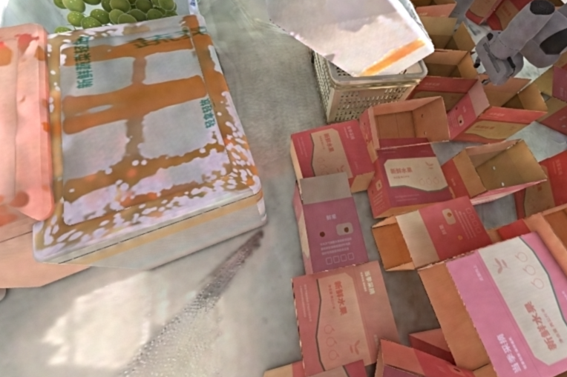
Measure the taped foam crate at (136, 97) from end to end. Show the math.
Actual size ≈ 74.7 cm
Edge pixels: (118, 24), (154, 267)
Size in pixels = √((154 - 118)² + (267 - 24)²) = 246 px
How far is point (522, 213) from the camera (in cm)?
111.7
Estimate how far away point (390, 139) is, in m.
1.033
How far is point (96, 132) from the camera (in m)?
0.623
